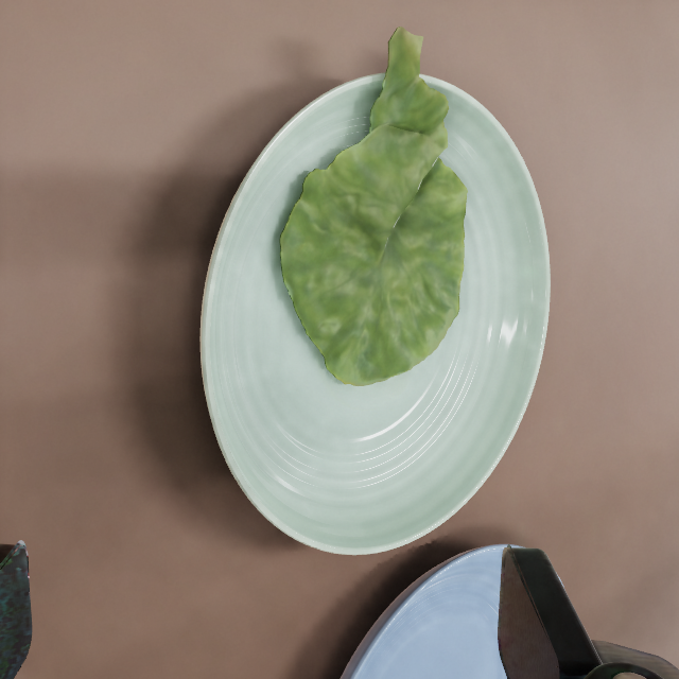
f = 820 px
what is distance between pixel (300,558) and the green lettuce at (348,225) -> roughly 147 mm
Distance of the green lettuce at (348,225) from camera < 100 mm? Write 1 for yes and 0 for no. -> 0
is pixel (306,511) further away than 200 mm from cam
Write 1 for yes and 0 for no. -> 1
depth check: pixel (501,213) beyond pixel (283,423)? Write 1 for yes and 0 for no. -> 1
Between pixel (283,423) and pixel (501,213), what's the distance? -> roughly 148 mm
